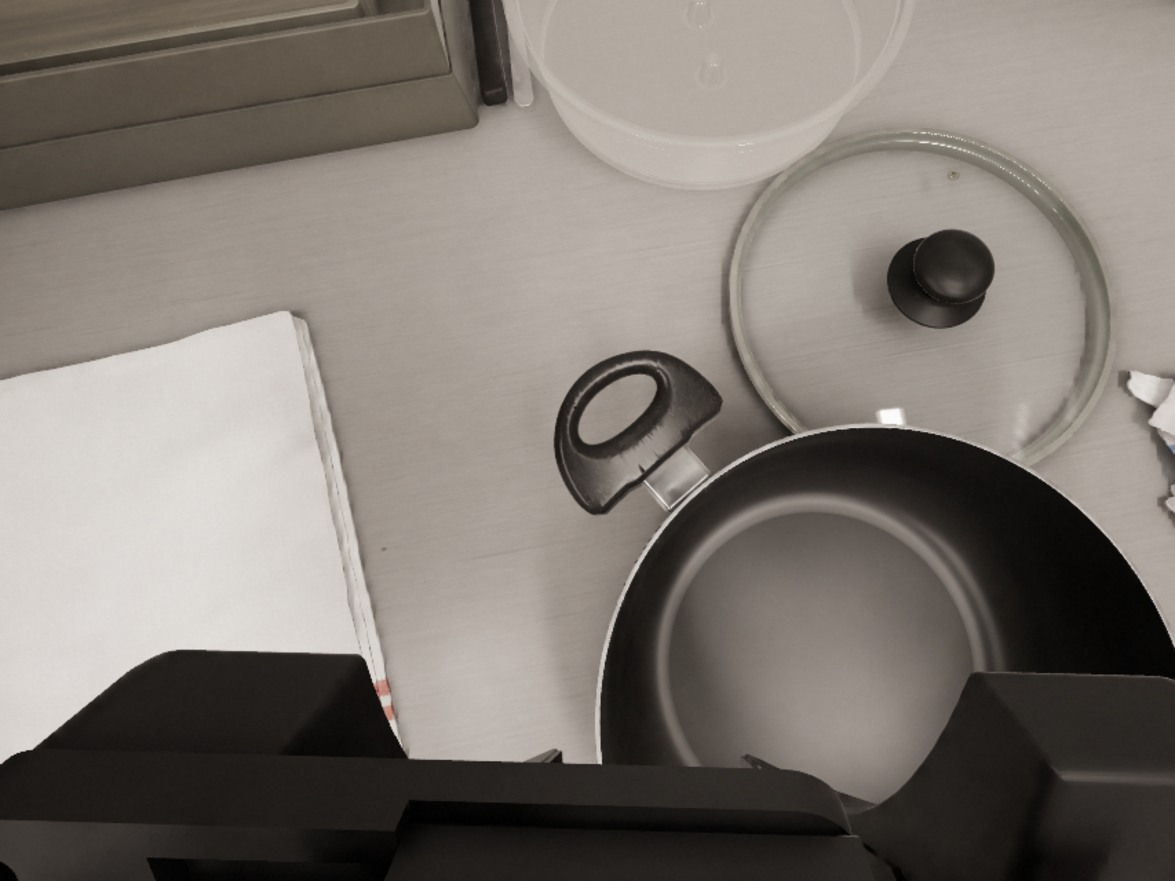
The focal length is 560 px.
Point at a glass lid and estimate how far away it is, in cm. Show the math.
Pixel: (1004, 344)
Edge pixels: (731, 263), (1116, 315)
Span in the image = √((1116 - 731)² + (315 - 263)²) = 388 px
Real span ≈ 24.5 cm
Distance = focal length × real span / span in the image = 560 × 24.5 / 388 = 35.4 cm
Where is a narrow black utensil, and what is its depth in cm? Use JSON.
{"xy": [491, 90], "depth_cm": 38.7}
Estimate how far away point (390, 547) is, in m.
0.344
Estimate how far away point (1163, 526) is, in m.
0.344
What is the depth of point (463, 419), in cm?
35.9
